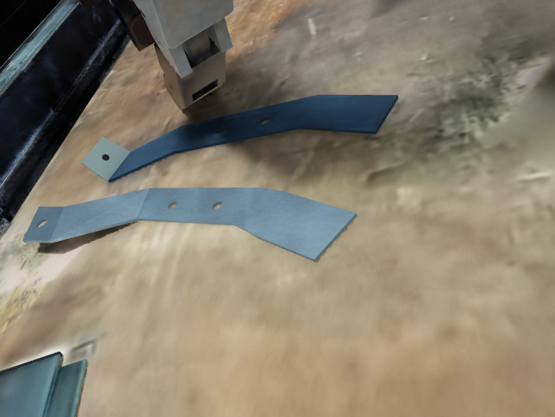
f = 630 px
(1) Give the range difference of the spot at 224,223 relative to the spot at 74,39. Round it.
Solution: About -0.28 m
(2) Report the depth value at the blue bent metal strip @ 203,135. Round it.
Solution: About 0.45 m
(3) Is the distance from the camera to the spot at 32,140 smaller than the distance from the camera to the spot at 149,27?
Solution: No
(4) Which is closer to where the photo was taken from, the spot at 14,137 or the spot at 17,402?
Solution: The spot at 17,402
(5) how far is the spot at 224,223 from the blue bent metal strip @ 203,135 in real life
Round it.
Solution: About 0.11 m
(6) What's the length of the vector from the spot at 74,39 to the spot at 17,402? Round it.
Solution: About 0.43 m
